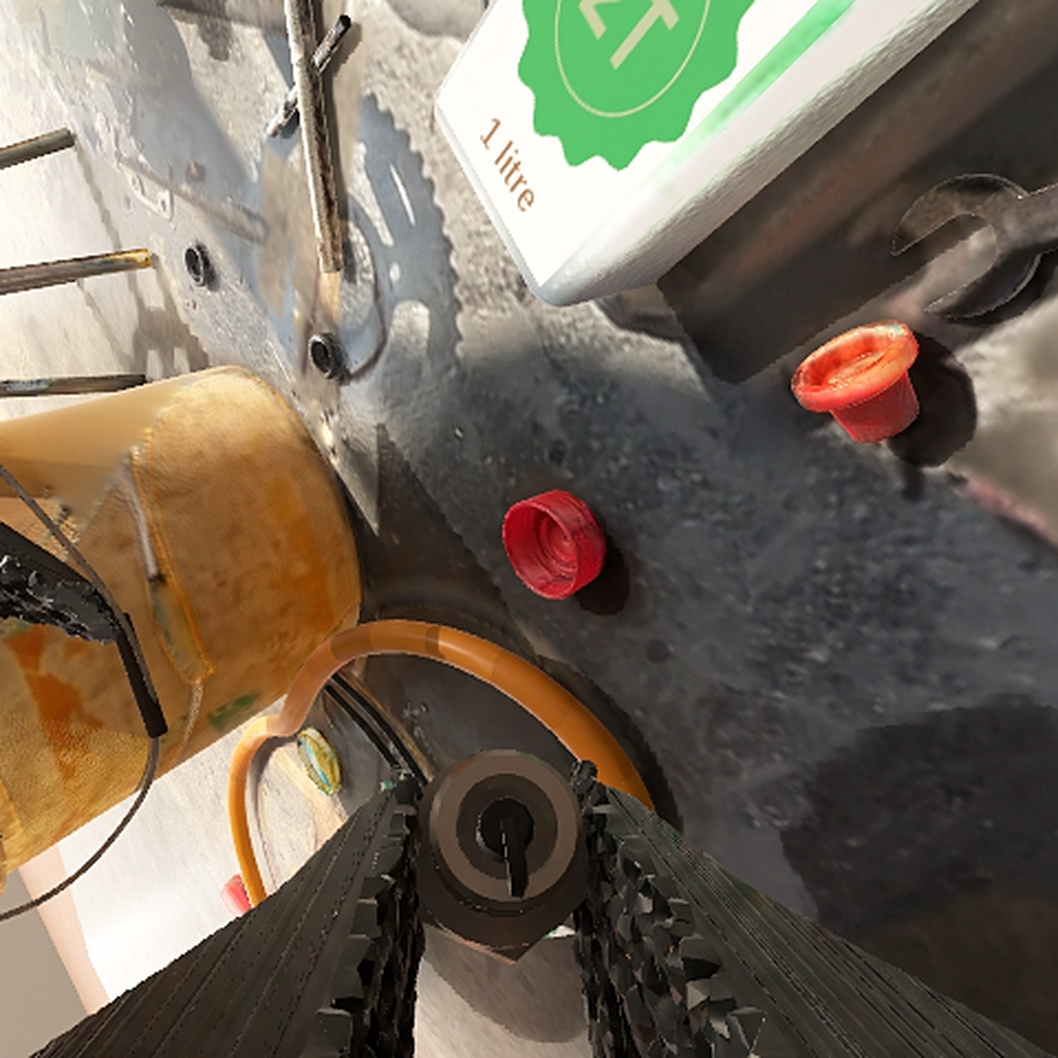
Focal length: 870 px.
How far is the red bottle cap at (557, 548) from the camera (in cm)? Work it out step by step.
Physical size ≈ 4.0 cm
Opposite edges: (532, 498), (577, 588)
Apparent size = sqrt((577 - 532)^2 + (588 - 498)^2) = 101 px
Distance from the camera = focal length * physical size / apparent size = 870 * 4.0 / 101 = 34.5 cm
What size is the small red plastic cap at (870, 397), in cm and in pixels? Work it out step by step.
Physical size ≈ 3.2 cm
Opposite edges: (840, 336), (889, 436)
Apparent size = sqrt((889 - 840)^2 + (436 - 336)^2) = 111 px
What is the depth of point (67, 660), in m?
0.40
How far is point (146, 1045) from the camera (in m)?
0.04
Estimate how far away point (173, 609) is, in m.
0.43
